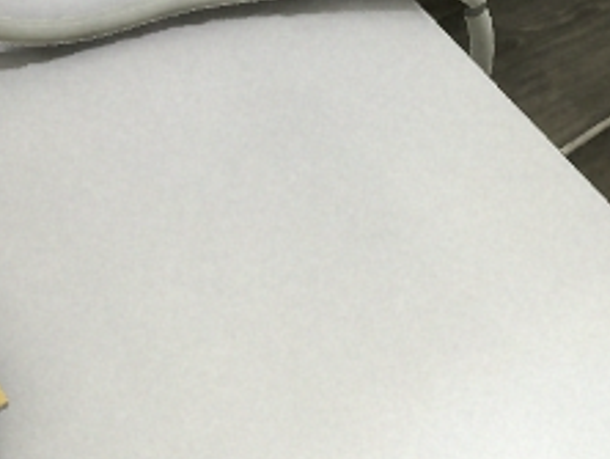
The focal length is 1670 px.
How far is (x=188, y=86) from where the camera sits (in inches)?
25.42

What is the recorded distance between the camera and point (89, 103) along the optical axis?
63.3 centimetres

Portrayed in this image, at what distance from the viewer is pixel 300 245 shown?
60.8 cm

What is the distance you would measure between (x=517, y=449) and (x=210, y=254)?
128mm

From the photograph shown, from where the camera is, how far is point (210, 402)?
563 millimetres

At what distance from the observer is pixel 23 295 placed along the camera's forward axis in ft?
1.892

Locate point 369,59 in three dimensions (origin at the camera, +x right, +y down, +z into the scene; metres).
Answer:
(0.026, -0.068, 0.669)

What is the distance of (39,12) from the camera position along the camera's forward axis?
0.657 meters

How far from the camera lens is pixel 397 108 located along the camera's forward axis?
0.656 m

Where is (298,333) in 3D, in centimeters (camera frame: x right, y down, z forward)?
(-0.2, 3.7, 58.5)

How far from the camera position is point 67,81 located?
63.8 centimetres

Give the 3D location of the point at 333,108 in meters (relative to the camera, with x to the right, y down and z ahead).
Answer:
(0.011, -0.047, 0.651)

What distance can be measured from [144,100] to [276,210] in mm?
70

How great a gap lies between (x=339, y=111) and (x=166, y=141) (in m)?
0.070

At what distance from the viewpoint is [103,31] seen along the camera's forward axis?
2.123 ft
